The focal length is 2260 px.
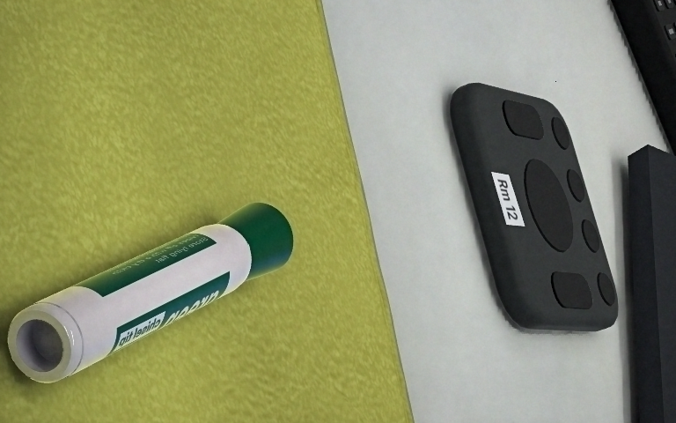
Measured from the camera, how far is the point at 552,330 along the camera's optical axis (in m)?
0.795

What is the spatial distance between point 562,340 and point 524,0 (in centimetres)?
14.6

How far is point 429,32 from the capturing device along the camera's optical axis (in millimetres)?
786

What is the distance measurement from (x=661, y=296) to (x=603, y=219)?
0.127ft

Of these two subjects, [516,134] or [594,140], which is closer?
[516,134]

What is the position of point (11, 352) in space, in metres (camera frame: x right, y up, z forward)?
(-0.075, -0.032, 0.518)

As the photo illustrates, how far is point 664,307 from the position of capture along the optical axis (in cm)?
85.0

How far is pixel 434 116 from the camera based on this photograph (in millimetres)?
768

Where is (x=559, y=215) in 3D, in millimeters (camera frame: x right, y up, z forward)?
(79, -1, 804)

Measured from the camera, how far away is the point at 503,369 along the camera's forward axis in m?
0.752

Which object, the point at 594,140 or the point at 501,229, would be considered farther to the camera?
the point at 594,140

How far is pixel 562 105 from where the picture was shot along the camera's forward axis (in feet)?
2.856

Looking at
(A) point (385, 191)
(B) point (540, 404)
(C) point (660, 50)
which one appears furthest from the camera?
(C) point (660, 50)

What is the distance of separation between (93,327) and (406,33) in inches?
10.92

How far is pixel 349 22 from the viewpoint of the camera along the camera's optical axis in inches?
28.93

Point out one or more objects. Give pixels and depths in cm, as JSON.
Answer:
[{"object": "green white marker", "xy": [67, 333], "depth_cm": 51.1}, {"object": "dark grey remote", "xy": [537, 181], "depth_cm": 79.7}]

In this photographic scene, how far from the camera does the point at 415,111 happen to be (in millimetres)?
756

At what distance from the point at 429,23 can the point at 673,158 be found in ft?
0.514
